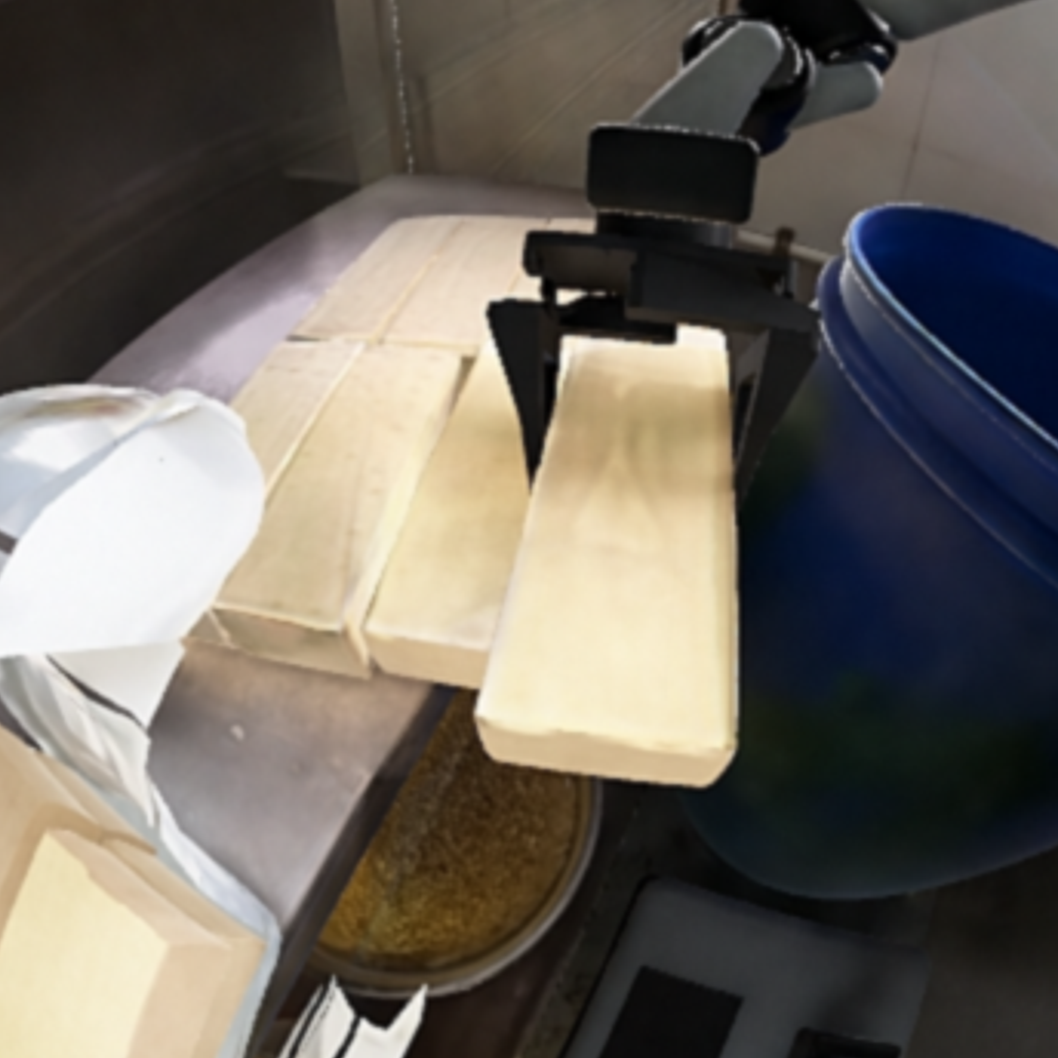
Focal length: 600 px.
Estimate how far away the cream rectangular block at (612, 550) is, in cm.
20.8
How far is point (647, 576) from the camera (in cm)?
19.9
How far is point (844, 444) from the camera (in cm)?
34.8
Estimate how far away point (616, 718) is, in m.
0.167
